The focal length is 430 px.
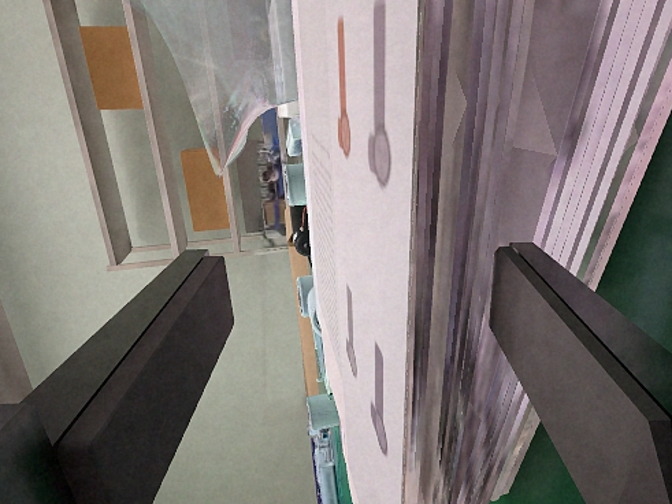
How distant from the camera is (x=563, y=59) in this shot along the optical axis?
0.100 m

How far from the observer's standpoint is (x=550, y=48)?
10.4cm

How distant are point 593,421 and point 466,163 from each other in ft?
0.299

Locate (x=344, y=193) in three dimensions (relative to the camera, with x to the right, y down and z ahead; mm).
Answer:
(3, -16, 118)

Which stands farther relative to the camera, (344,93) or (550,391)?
(344,93)

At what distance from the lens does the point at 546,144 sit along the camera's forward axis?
10.8 centimetres

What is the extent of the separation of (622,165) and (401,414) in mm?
87

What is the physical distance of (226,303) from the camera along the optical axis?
0.076 meters

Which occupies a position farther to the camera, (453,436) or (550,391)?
(453,436)

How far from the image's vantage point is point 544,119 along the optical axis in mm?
108

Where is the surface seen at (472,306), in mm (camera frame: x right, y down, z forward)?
(46, 18, 140)

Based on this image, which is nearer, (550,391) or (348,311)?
(550,391)

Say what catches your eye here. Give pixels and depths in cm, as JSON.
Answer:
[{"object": "white cardboard box blank", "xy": [379, 144], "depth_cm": 8.0}]

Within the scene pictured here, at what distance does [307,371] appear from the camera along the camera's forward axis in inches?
46.28

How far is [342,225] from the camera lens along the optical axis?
126 mm

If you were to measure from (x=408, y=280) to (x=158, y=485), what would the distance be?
0.046 meters

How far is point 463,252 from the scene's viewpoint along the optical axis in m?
0.134
